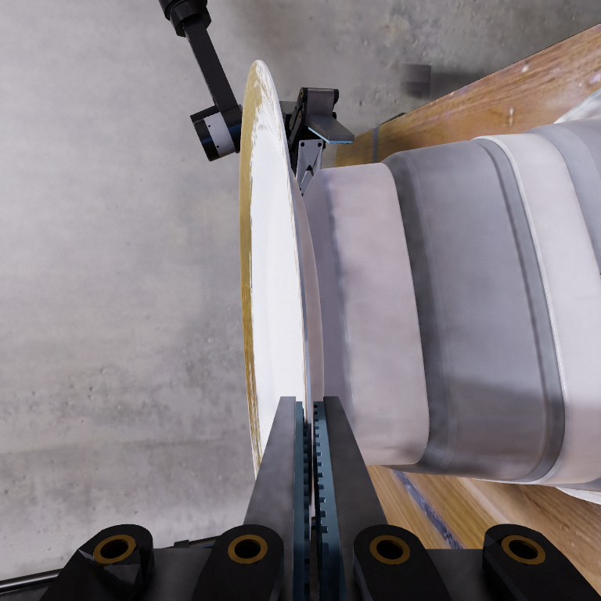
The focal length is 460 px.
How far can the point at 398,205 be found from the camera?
203 millimetres

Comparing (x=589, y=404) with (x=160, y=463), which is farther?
(x=160, y=463)

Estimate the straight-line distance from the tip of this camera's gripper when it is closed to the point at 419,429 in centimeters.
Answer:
6.4

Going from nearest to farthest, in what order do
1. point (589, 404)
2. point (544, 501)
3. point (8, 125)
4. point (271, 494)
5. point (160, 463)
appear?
1. point (271, 494)
2. point (589, 404)
3. point (544, 501)
4. point (8, 125)
5. point (160, 463)

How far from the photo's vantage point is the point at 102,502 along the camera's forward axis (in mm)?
955

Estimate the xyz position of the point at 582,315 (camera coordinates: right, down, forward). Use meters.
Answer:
(0.114, 0.006, 0.187)

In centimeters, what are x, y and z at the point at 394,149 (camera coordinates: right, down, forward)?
(12.7, -20.6, 62.5)

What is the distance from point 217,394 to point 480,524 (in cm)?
61.2

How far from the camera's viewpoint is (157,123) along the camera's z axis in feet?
2.743

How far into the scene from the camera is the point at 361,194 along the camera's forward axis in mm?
203

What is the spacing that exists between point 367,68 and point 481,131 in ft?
1.774

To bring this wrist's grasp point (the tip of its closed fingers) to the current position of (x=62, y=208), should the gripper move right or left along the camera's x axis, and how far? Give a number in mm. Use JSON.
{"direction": "left", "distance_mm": 433}

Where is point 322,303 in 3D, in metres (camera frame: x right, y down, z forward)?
(0.011, 0.001, 0.217)

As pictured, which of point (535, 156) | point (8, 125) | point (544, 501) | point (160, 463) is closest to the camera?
point (535, 156)

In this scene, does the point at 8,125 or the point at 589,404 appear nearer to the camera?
the point at 589,404

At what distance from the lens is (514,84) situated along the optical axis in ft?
1.252

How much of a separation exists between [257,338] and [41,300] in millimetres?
683

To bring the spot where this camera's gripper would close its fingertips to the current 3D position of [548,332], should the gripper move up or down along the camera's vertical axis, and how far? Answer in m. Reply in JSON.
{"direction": "up", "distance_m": 0.028}

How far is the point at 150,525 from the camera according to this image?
3.230 ft

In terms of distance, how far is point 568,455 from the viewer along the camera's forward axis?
0.599 ft

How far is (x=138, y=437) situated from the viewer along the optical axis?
94.2cm

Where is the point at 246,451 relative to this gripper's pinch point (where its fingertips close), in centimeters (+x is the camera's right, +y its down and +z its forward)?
(-11.8, 28.5, 85.4)

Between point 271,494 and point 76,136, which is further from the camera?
point 76,136

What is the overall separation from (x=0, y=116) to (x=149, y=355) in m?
0.491

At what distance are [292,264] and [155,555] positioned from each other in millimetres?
159

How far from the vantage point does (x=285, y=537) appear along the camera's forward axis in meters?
0.080

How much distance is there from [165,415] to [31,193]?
0.487 meters
